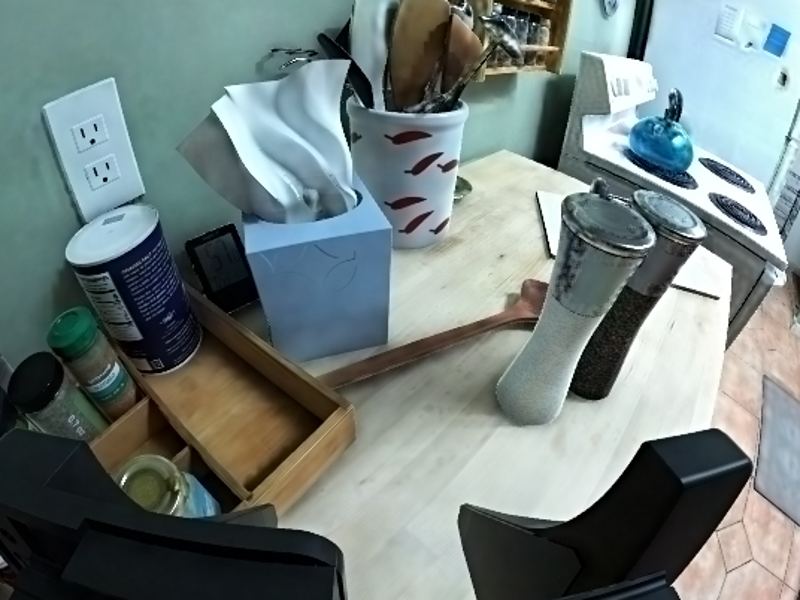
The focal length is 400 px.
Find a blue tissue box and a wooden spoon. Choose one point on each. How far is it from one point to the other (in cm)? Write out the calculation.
Blue tissue box: pixel (341, 296), depth ≈ 32.4 cm
Wooden spoon: pixel (391, 358), depth ≈ 35.4 cm
Difference in the image plane ≈ 6.9 cm
Depth difference = 35.4 − 32.4 = 3.0 cm
Straight-line distance = √(difference in the image plane² + depth difference²) = √(6.9² + 3.0²) = 7.5 cm
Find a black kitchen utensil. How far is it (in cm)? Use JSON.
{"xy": [330, 45], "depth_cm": 29.8}
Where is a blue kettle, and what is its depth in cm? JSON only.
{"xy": [654, 145], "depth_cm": 73.5}
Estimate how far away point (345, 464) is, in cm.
29.9
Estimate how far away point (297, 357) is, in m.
0.362
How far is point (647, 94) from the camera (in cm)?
96.1
